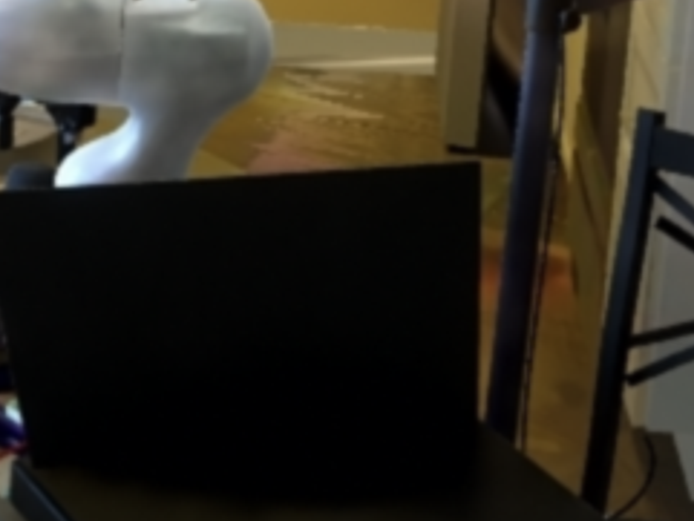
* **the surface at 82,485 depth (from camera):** 2.54 metres.
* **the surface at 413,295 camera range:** 2.67 metres.
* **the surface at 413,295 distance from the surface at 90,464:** 0.30 metres.
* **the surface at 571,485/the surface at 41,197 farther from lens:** The surface at 571,485.
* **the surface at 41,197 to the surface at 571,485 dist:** 2.62 metres.
